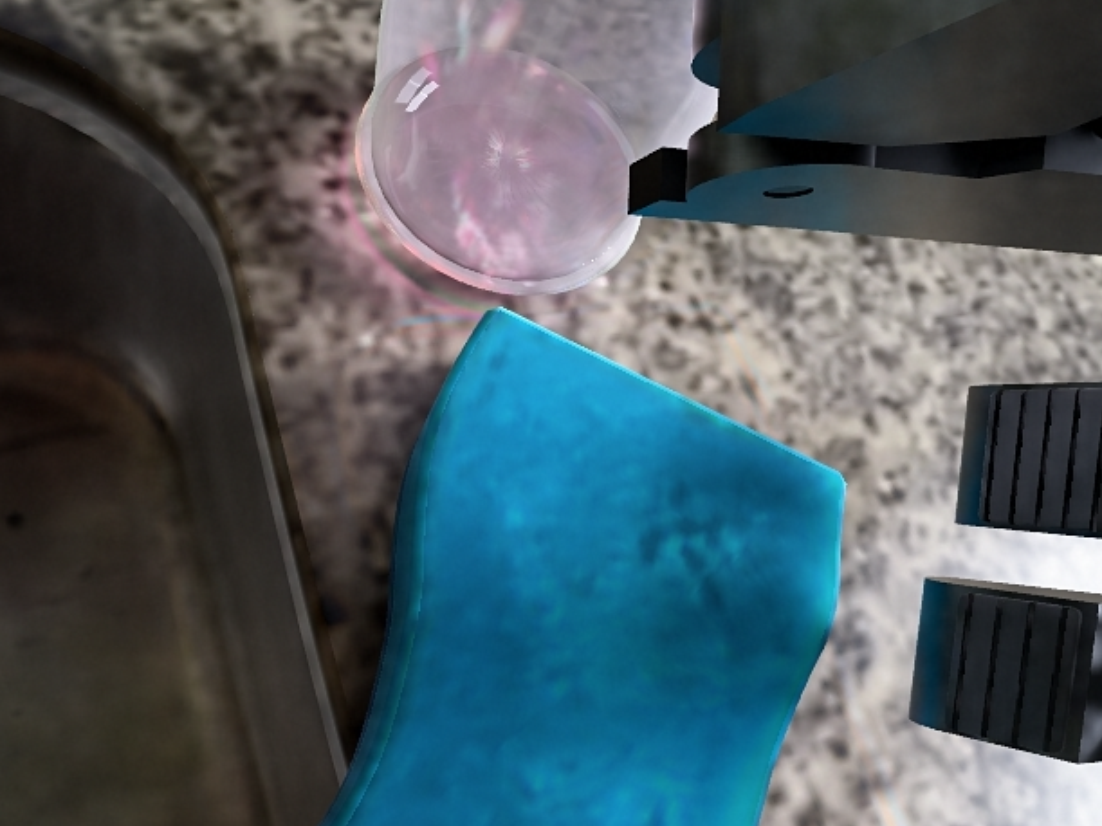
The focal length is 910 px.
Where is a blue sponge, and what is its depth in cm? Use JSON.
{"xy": [541, 792], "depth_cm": 13.2}
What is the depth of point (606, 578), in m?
0.146
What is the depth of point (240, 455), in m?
0.234
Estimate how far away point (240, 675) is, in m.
0.284
